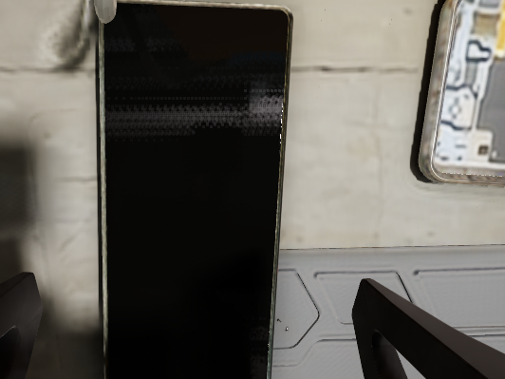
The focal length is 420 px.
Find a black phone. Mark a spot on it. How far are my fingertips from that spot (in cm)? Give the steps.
Where the fingertips would meet: at (200, 292), depth ≈ 11.9 cm
Black phone: at (173, 102), depth ≈ 17.0 cm
Forward = object depth - fingertip depth = 17.0 - 11.9 = 5.1 cm
Right of the fingertips ≈ -1.4 cm
Down from the fingertips ≈ -6.9 cm
Total distance = sqrt(forward^2 + right^2 + down^2) = sqrt(5.1^2 + (-1.4)^2 + (-6.9)^2) = 8.7 cm
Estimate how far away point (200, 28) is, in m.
0.165
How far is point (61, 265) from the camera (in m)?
0.194
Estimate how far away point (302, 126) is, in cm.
18.6
